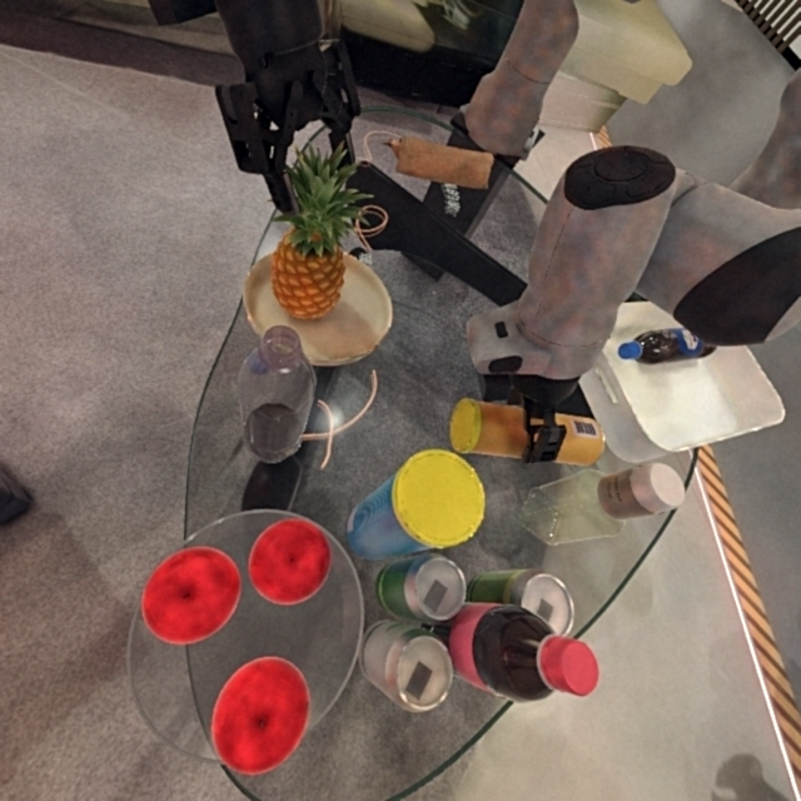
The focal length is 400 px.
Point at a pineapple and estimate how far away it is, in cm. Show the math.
Location: (317, 242)
Edge pixels: (294, 316), (344, 140)
Apparent span = √((344 - 294)² + (316 - 140)²) = 183 px
Actual span ≈ 20.4 cm
Distance from the camera = focal length · actual span / apparent span = 400 · 20.4 / 183 = 44.6 cm
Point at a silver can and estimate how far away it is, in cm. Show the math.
Location: (404, 677)
Edge pixels: (382, 691), (432, 632)
Apparent span = √((432 - 382)² + (691 - 632)²) = 77 px
Actual span ≈ 6.4 cm
Distance from the camera = focal length · actual span / apparent span = 400 · 6.4 / 77 = 33.2 cm
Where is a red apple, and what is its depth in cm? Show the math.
Location: (262, 719)
Edge pixels: (219, 694), (301, 736)
Apparent span = √((301 - 219)² + (736 - 694)²) = 92 px
Actual span ≈ 7.3 cm
Distance from the camera = focal length · actual span / apparent span = 400 · 7.3 / 92 = 31.7 cm
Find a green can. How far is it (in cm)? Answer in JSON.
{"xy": [406, 596], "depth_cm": 34.4}
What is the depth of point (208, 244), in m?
1.000
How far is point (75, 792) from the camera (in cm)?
57.0
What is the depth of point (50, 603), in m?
0.642
